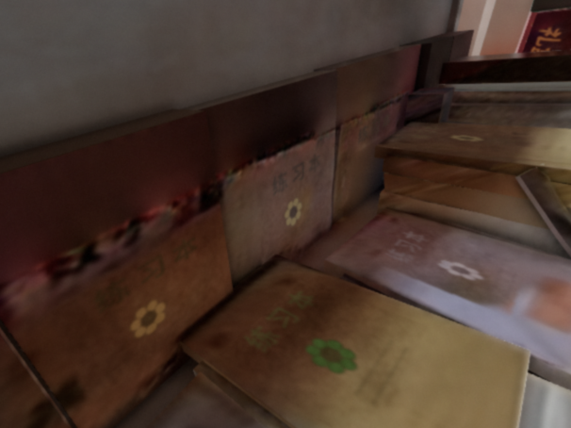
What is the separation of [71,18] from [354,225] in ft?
1.18

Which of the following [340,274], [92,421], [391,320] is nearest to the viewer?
[92,421]

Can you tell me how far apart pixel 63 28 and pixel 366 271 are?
0.922ft

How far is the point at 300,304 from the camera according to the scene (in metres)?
0.27

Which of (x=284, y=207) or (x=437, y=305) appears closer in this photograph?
(x=437, y=305)

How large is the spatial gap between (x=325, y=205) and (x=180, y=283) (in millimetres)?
220

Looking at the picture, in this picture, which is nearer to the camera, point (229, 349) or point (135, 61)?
point (135, 61)

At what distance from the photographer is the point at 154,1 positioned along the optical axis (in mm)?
192

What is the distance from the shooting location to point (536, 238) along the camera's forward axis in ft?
1.13

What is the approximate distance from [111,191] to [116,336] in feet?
0.30

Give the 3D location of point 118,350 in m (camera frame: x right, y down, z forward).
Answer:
(-0.109, 0.089, 0.183)

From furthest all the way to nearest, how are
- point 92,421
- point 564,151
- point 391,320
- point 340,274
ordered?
point 564,151, point 340,274, point 391,320, point 92,421

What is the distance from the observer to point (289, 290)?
0.913 feet

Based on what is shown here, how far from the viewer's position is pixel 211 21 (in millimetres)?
230

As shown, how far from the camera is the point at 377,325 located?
0.25 m

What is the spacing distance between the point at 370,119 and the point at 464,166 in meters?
0.13

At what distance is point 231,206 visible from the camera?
260 millimetres

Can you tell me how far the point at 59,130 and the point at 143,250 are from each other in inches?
3.22

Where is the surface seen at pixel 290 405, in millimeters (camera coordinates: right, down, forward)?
(1, 119, 190)

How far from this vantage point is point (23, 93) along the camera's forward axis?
143 mm

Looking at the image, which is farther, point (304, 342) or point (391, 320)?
point (391, 320)

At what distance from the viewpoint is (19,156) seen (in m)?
0.14

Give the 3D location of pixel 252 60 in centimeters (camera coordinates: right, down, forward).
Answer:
(-3.1, -12.6, 27.5)
